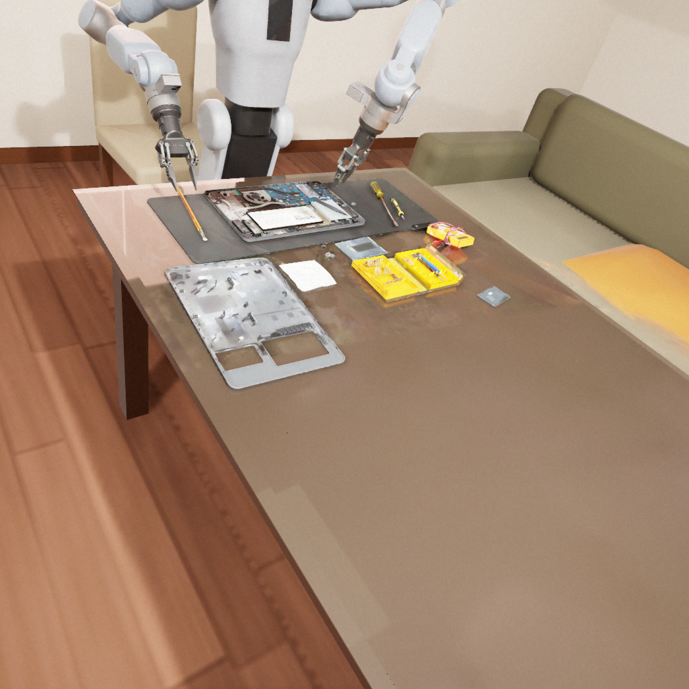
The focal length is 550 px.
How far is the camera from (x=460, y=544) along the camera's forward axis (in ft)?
2.731

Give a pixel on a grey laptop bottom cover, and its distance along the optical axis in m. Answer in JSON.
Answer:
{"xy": [223, 293], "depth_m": 1.161}

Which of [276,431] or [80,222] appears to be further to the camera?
[80,222]

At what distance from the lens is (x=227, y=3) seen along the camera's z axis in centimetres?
137.0

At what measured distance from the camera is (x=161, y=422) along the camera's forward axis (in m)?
1.808

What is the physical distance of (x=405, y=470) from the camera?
916mm

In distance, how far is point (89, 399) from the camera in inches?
71.35

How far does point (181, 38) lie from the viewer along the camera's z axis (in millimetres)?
2271

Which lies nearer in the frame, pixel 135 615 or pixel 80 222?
pixel 135 615

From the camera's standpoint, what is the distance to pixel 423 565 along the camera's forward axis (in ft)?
2.599

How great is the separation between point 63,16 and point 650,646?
3167 mm

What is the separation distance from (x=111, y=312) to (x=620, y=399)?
1810mm

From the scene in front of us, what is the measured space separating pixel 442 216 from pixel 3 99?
90.05 inches

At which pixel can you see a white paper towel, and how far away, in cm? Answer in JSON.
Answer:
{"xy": [299, 273], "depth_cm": 127.9}

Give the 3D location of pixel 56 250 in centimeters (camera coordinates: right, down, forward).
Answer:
(-124.3, -40.6, 236.2)

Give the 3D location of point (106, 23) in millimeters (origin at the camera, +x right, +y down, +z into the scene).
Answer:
(-631, -851, 1450)

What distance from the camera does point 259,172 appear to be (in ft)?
5.809

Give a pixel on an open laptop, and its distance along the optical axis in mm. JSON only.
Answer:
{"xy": [288, 208], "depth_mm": 1474}

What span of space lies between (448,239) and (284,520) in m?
0.998

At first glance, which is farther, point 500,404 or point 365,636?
point 500,404
